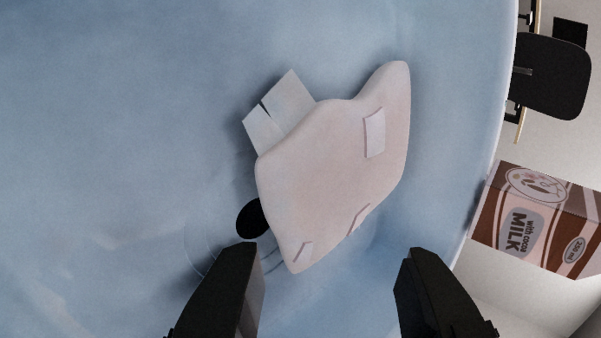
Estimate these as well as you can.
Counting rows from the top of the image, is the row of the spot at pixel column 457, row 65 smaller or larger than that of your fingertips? The row number is smaller for the spot at pixel column 457, row 65.
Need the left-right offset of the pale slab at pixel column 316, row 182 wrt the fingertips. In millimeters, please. About 5 millimetres to the left, I think.
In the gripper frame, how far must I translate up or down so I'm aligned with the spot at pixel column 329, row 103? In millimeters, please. The gripper should go 56 millimetres up.
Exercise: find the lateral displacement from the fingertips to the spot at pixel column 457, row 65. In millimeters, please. That's 62 millimetres to the right.
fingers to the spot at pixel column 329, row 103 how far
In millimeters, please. Approximately 60 millimetres.
